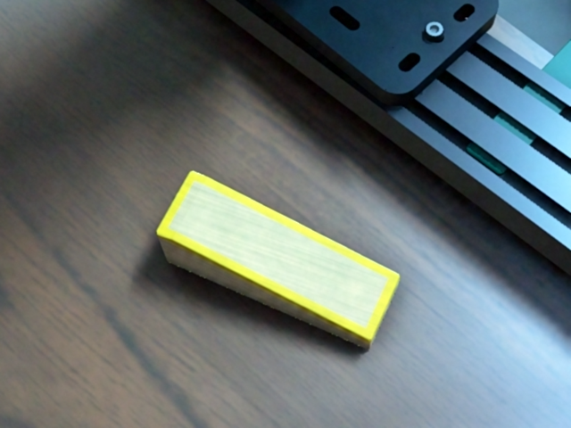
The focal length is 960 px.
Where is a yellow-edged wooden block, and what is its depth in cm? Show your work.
Location: (294, 273)
Edges: (167, 209), (383, 317)
Size in the image = sqrt((383 - 167)^2 + (317 - 209)^2) = 241 px
Real size ≈ 9.8 cm
Distance from the camera = focal length * real size / size in the image = 960 * 9.8 / 241 = 39.0 cm
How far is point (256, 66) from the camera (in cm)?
45.4
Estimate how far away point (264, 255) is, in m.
0.388
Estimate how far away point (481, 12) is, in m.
0.411
